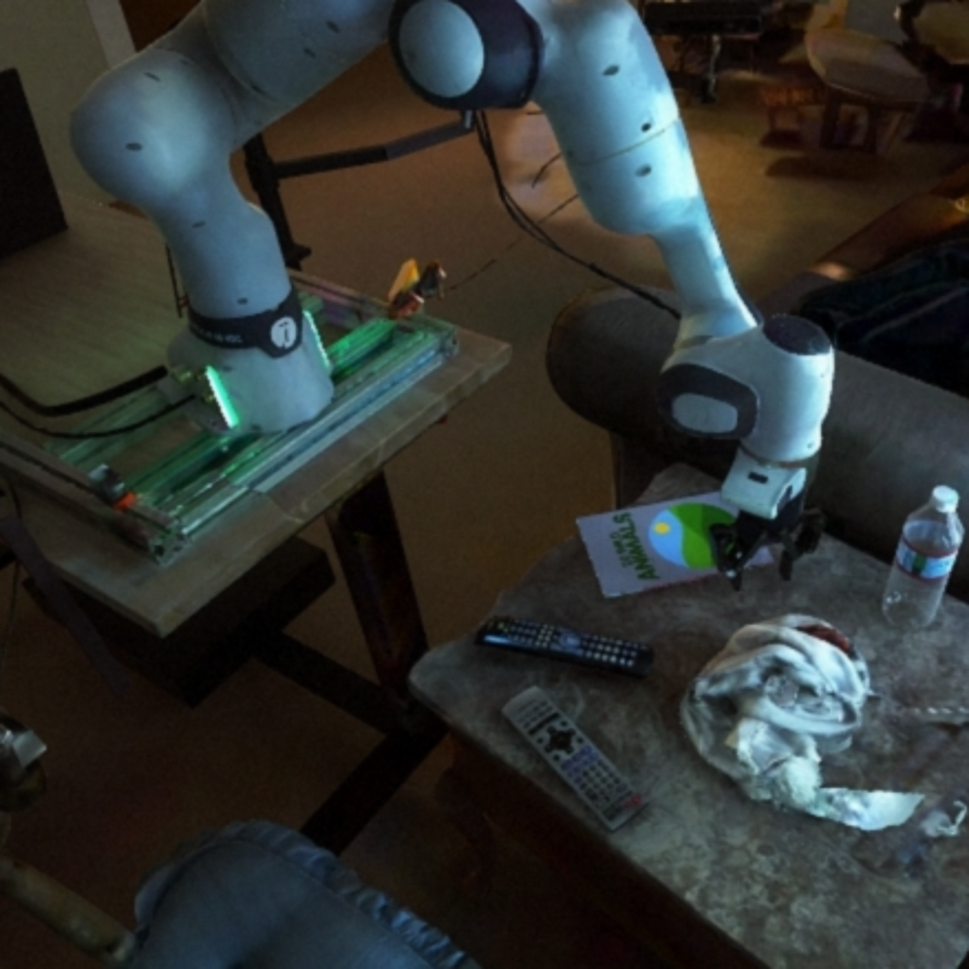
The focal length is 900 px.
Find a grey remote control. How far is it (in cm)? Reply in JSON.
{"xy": [610, 808], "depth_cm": 91.1}
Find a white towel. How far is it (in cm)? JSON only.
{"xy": [775, 755], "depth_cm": 91.2}
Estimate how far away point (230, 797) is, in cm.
159.9
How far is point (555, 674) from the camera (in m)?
1.054
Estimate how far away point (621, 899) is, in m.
1.081
